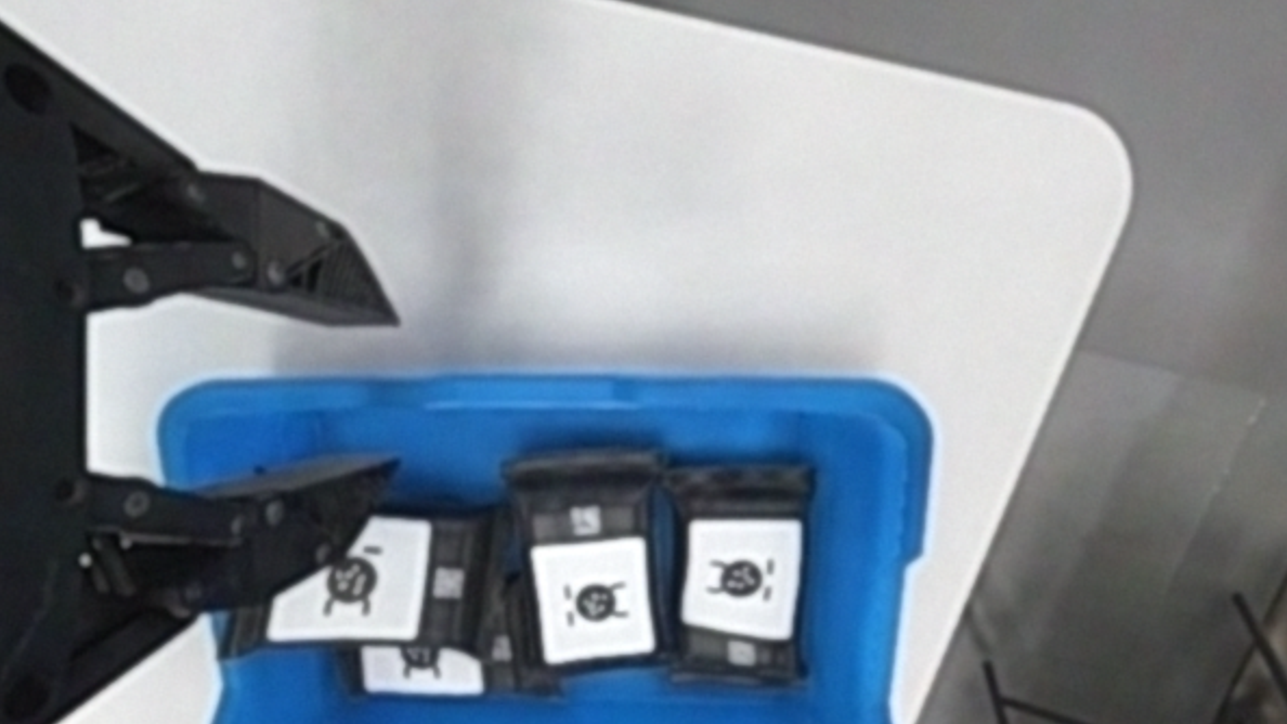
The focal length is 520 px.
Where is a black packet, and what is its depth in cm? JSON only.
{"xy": [739, 575], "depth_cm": 26.8}
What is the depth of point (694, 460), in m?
0.29
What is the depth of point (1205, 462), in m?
1.02
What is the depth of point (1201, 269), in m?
0.95
